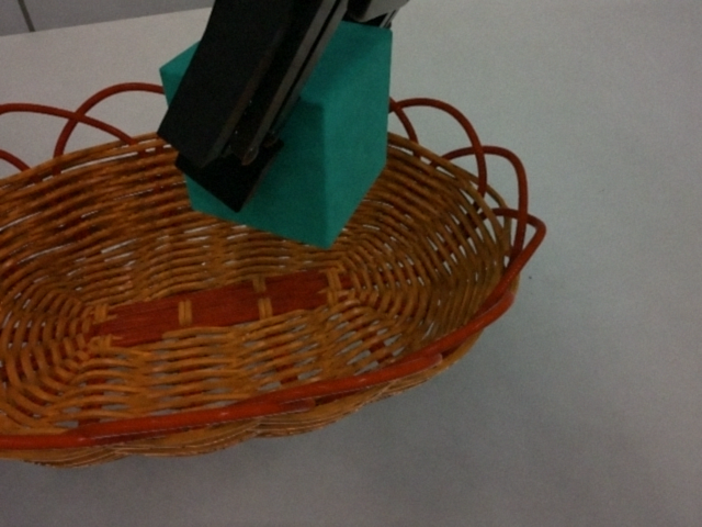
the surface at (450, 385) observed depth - 242 mm
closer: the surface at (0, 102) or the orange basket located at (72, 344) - The orange basket located at (72, 344)
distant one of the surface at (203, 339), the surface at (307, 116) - The surface at (203, 339)
